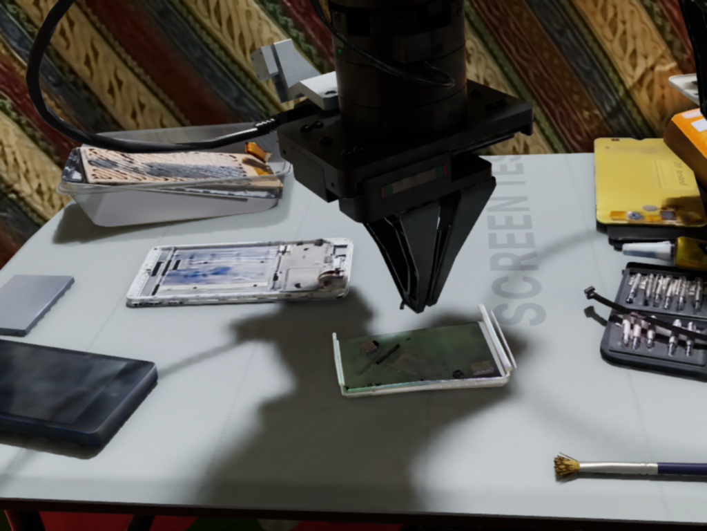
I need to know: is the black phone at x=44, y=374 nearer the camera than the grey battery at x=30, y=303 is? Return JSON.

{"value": true}

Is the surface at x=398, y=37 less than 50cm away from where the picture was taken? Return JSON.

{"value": true}

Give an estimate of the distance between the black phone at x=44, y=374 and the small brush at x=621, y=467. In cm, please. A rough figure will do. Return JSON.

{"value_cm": 28}

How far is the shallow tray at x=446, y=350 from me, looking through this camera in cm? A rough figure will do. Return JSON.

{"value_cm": 44}

